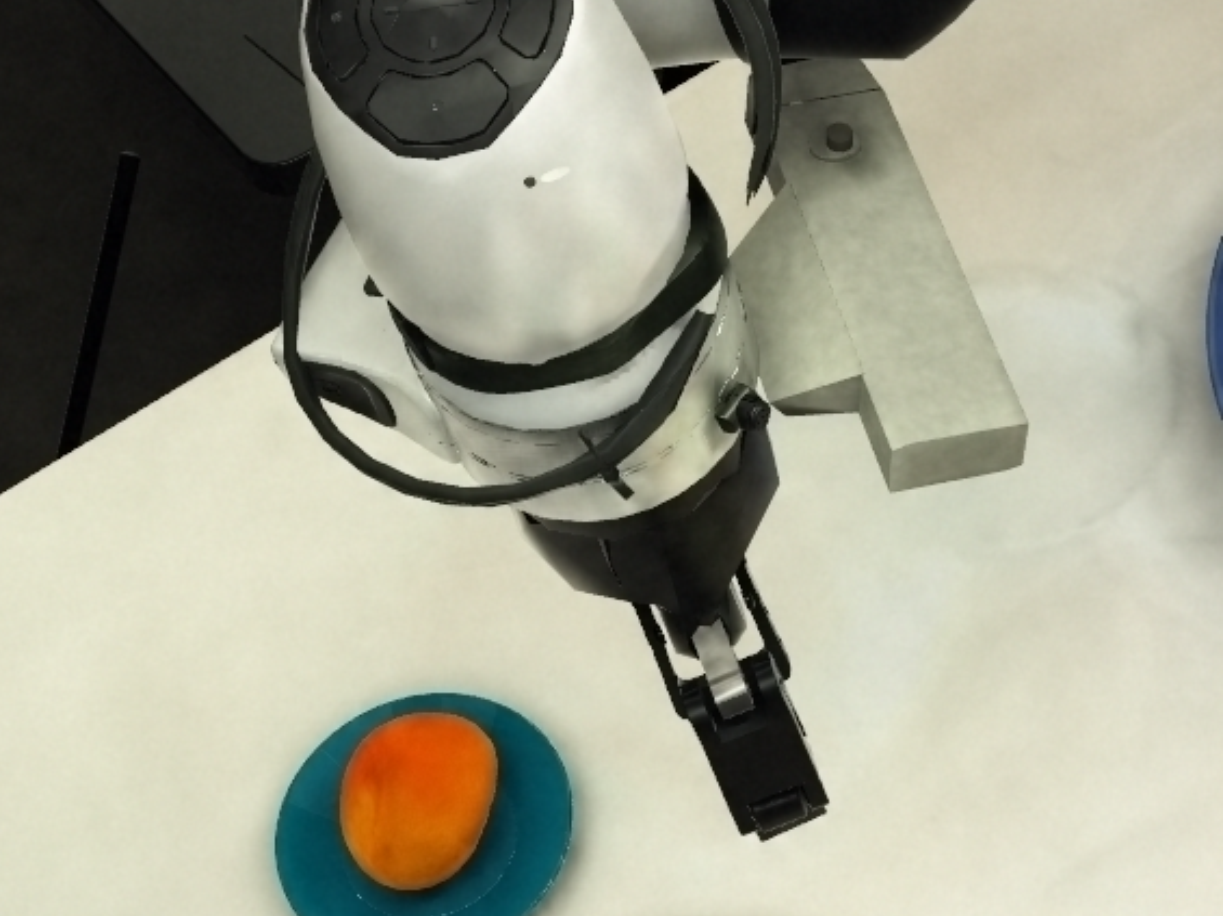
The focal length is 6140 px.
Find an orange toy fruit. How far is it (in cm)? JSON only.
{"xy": [405, 817], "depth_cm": 192.4}
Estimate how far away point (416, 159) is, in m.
1.51
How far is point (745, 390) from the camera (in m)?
1.62
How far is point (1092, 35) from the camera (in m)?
2.07
